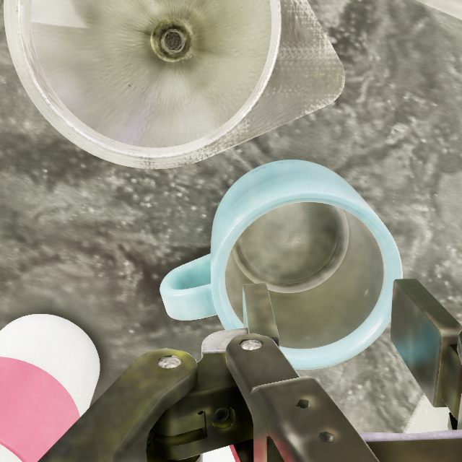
L/R of the spot at pixel 224,286 w.r.t. gripper: left
the spot at pixel 208,295 sideways distance from gripper: 4.0 centimeters to the left
remaining TCP advance to the spot at pixel 208,295: 6.2 centimeters
the spot at pixel 349,271 left/right from fingers: 3.4 centimeters to the right
approach-axis distance from the fingertips to the spot at pixel 349,271: 10.9 centimeters
